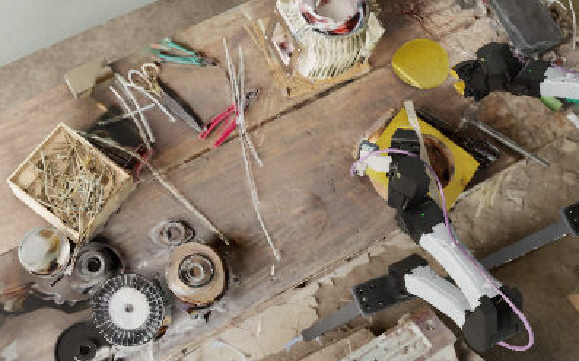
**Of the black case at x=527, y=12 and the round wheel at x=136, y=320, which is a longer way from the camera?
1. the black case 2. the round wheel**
1

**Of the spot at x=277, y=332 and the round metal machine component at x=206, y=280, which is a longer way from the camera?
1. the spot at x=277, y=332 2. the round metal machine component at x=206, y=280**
1

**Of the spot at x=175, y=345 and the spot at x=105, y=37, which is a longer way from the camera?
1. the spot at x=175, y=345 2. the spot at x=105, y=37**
2

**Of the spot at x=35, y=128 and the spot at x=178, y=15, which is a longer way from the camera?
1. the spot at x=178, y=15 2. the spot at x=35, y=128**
1

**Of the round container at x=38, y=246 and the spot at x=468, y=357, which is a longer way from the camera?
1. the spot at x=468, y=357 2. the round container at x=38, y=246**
1

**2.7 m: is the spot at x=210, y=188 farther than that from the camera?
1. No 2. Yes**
1

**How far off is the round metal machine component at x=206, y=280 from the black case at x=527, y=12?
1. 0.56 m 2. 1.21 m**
2

